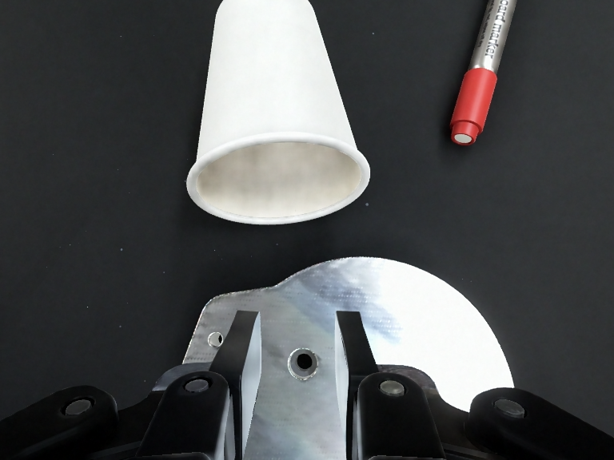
the white cup at (292, 148) vs point (216, 119) closest: Point (216, 119).
greater camera distance (point (530, 247), point (101, 79)): Point (101, 79).
less depth (point (372, 383) vs point (404, 33)): Point (372, 383).
the white cup at (292, 148) / the marker at (503, 16) distance: 154 millimeters.
estimated depth of the marker at (503, 16): 248 millimeters.
measured depth of point (245, 235): 240 millimeters.
